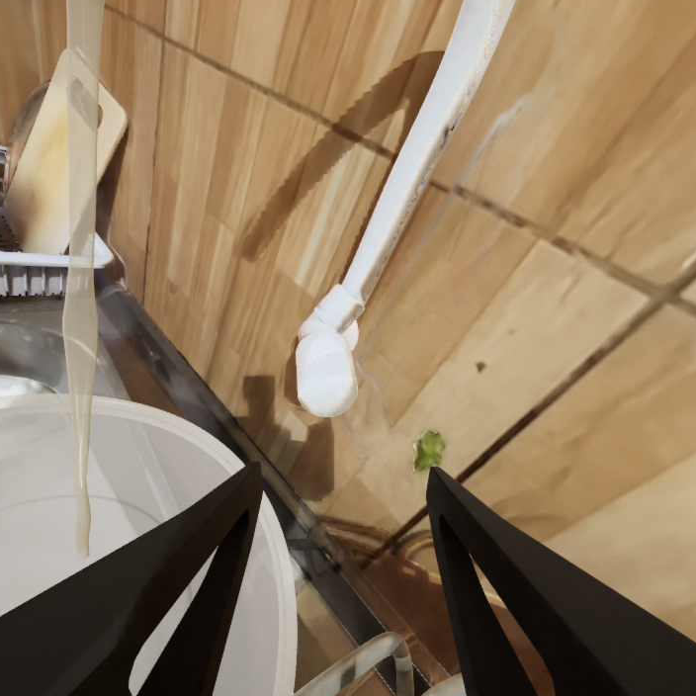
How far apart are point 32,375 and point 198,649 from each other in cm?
34.0

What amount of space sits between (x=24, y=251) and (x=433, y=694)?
2.407 feet

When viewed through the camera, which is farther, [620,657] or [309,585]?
[309,585]

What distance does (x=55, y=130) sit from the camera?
17.63 inches

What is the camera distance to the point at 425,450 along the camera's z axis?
23.8 cm

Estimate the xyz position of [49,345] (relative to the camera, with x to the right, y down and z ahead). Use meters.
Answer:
(-0.276, -0.001, 0.274)

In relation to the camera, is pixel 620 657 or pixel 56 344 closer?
pixel 620 657

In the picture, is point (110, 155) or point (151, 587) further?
point (110, 155)

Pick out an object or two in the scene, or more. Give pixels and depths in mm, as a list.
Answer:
- white cylindrical fitting (321, 383): 165 mm
- white tap spout (477, 51): 142 mm

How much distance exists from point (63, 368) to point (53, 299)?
0.928 ft

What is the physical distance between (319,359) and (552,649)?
145 millimetres

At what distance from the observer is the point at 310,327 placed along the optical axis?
209 millimetres

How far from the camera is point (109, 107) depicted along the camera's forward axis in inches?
15.68

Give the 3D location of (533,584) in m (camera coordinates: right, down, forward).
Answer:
(0.030, 0.039, 0.049)

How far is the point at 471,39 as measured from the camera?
0.140 m

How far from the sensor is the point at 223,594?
0.077 metres

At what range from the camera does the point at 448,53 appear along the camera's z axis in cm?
14.7

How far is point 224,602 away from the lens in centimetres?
7.6
